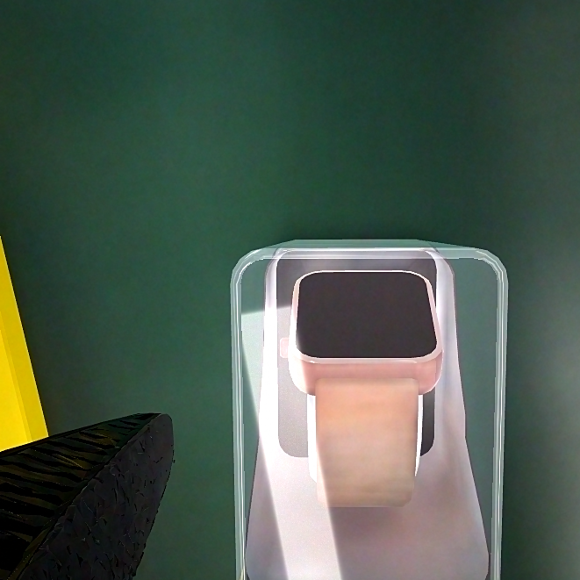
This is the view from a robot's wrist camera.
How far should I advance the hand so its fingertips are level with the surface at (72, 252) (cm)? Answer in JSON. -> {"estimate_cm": 14.5}
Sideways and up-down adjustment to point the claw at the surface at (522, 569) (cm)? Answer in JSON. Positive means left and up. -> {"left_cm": -6.9, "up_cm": -13.2}
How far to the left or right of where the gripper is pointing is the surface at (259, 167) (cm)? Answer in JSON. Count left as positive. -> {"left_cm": 4.1}
